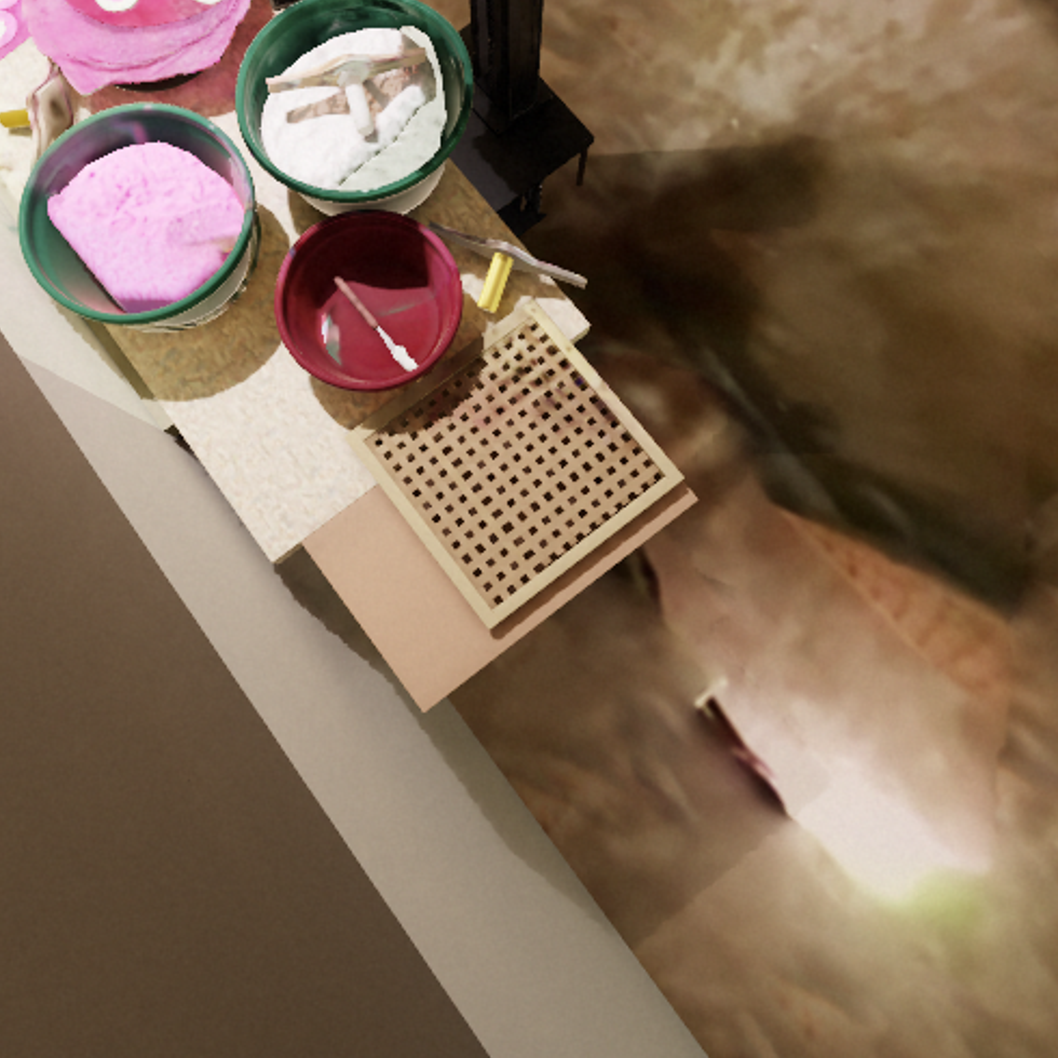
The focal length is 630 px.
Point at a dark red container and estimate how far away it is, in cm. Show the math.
Position in the image: (314, 316)
Edges: (274, 301), (463, 301)
Span in pixels = 463 - 274 = 189 px
Actual span ≈ 30.6 cm
Depth = focal length × actual span / span in pixels = 630 × 30.6 / 189 = 102.0 cm
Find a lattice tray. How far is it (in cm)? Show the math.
Position in the image: (510, 331)
Edges: (417, 533), (607, 386)
Span in pixels = √((607 - 417)² + (533 - 386)²) = 240 px
Actual span ≈ 39.8 cm
Depth = focal length × actual span / span in pixels = 630 × 39.8 / 240 = 104.5 cm
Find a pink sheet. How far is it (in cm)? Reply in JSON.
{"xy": [89, 48], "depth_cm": 111.7}
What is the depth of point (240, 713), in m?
0.66
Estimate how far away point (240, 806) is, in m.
0.54
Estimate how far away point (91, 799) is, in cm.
40.3
